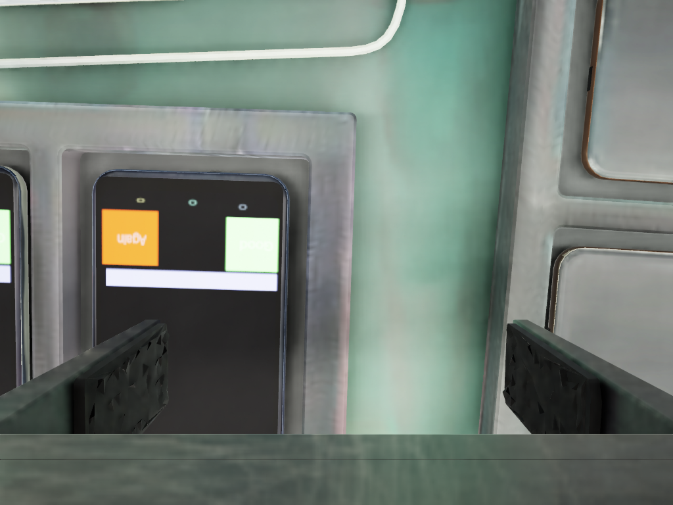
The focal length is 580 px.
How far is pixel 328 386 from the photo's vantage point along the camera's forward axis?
8.41 inches

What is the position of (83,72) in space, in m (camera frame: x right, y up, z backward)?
(-0.098, 0.070, -0.225)

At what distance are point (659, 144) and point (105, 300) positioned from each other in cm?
21.5

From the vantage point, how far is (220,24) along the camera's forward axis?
223 mm

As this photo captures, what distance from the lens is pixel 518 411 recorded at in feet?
0.48

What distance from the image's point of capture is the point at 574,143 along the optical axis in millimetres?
222

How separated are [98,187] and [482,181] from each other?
14.7 centimetres

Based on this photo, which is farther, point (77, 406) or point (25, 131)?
point (25, 131)

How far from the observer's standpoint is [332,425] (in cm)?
21.5

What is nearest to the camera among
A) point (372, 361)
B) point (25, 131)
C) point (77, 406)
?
point (77, 406)

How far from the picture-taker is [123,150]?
0.21 metres

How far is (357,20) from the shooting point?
223 mm

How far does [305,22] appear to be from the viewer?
223 mm

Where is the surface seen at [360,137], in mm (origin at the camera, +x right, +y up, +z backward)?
(9, 45, -227)

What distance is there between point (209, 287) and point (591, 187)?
15.2 centimetres

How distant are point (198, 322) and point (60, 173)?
0.239 ft

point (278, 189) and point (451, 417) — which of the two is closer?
point (278, 189)
